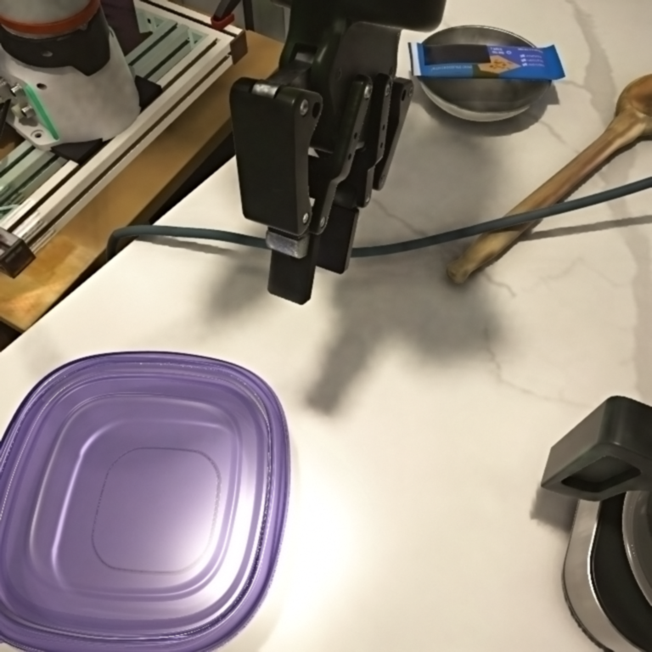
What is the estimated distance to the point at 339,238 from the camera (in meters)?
0.30

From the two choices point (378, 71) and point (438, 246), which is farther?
point (438, 246)

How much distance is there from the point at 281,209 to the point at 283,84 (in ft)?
0.15

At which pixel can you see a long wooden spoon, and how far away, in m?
(629, 115), 0.515 m

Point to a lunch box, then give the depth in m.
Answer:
(166,366), 0.352 m

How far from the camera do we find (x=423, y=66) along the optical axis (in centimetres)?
52.5

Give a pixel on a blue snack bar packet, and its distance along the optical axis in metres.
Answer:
(503, 58), 0.530 metres

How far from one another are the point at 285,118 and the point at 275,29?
1378mm

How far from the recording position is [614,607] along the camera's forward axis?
295mm

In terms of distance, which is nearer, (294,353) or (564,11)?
(294,353)

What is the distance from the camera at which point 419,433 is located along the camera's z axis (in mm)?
389

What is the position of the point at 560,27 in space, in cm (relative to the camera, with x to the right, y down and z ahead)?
(26.1, -33.2, 61.7)

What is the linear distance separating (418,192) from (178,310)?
0.23m

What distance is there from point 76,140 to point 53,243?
5.60 inches

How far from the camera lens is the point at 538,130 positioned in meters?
0.54

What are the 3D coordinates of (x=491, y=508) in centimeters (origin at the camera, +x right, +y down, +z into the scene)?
(10.9, 12.0, 36.4)

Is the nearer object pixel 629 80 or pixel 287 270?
pixel 287 270

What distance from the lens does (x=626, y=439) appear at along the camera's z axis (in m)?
0.24

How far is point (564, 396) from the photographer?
0.40m

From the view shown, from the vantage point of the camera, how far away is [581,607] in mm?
317
